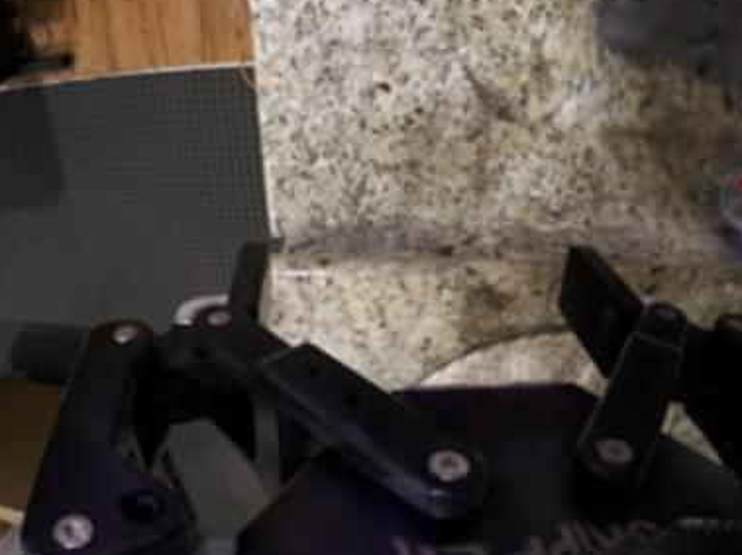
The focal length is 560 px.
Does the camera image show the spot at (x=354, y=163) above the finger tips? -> Yes.
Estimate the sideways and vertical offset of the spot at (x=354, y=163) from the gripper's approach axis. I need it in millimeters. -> Go 6 millimeters right and 97 millimeters down.
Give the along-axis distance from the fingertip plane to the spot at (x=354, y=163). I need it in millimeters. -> Roughly 416 millimeters.
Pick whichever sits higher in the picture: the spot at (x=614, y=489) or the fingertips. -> The fingertips are higher in the picture.
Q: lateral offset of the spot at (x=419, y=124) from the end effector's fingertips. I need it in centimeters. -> About 7.1 centimeters right, I think.
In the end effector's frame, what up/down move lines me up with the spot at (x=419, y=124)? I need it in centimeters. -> You'd move 5.1 centimeters down.
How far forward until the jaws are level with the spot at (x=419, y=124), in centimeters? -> Roughly 40.3 centimeters ahead of the tips.
